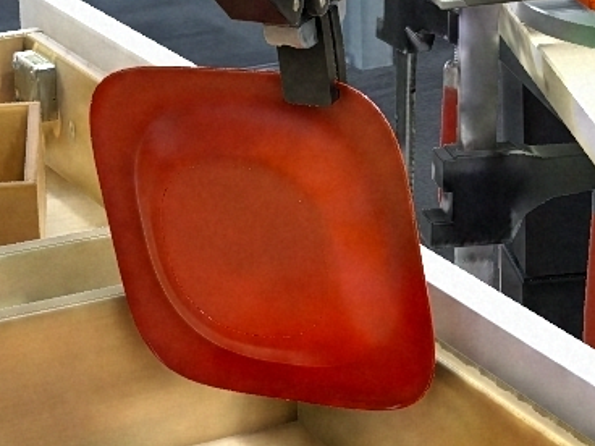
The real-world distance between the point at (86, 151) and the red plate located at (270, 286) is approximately 45 centimetres.
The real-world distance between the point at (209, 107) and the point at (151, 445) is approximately 19 centimetres.
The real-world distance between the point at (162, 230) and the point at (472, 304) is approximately 13 centimetres.
